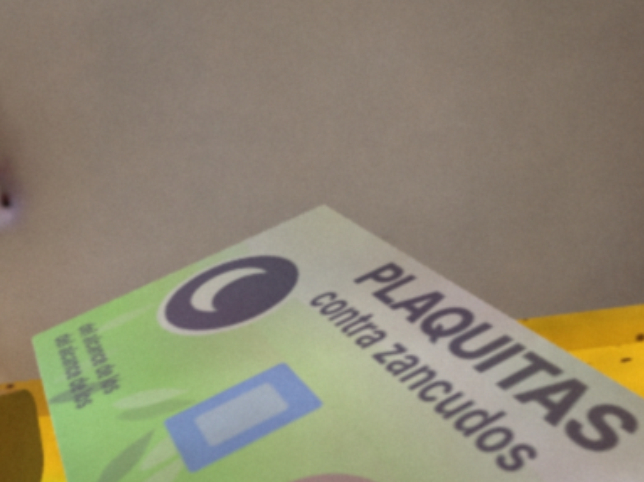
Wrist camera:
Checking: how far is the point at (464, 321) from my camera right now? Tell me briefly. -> Maybe 0.129 metres.
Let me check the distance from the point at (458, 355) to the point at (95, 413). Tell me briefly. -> Estimated: 0.071 metres.
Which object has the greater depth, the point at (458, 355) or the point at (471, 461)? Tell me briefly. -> The point at (458, 355).
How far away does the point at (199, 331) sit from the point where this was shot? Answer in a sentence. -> The point at (199, 331) sits about 0.150 metres away.
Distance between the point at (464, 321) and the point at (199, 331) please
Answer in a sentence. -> I get 0.060 metres.
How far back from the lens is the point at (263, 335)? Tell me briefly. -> 0.142 metres.
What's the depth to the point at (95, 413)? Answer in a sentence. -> The point at (95, 413) sits about 0.131 metres away.
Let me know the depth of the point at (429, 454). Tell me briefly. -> Estimated at 0.099 metres.
